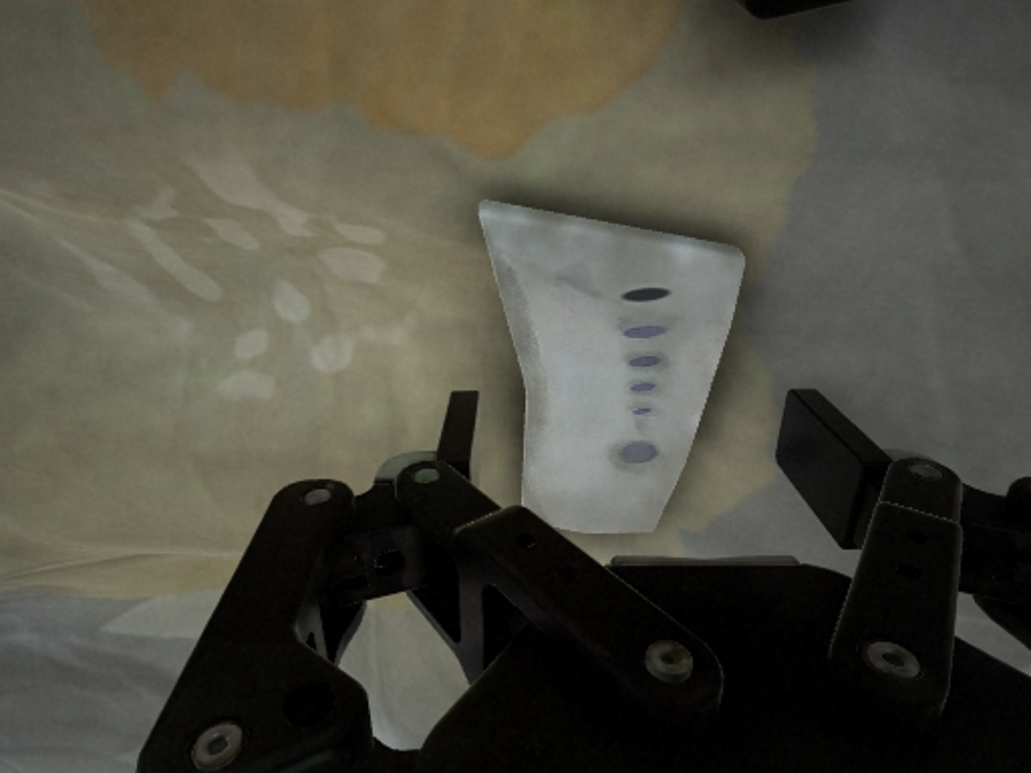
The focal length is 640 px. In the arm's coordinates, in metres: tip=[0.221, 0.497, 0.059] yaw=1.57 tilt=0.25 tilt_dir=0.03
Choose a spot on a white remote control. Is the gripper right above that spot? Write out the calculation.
White remote control: at (597, 302)
Spot straight below the gripper: (611, 363)
Offset right in the image: about -0.006 m
Offset up in the image: about 0.021 m
Image right, in the arm's axes = (cos(yaw), sin(yaw)) = (cos(1.57), sin(1.57)) = (0.001, 1.000)
Image up, in the arm's axes = (-sin(yaw), cos(yaw)) = (-1.000, 0.001)
Move = offset right * image right + offset up * image up = -0.006 * (0.001, 1.000) + 0.021 * (-1.000, 0.001) = (-0.021, -0.006) m
Goal = tip + move = (0.221, 0.497) + (-0.021, -0.006) = (0.200, 0.491) m
Length of the move = sqrt((-0.021)^2 + (-0.006)^2) = 0.022 m
Lined up (within 0.02 m)? 0.022 >= 0.02, so no
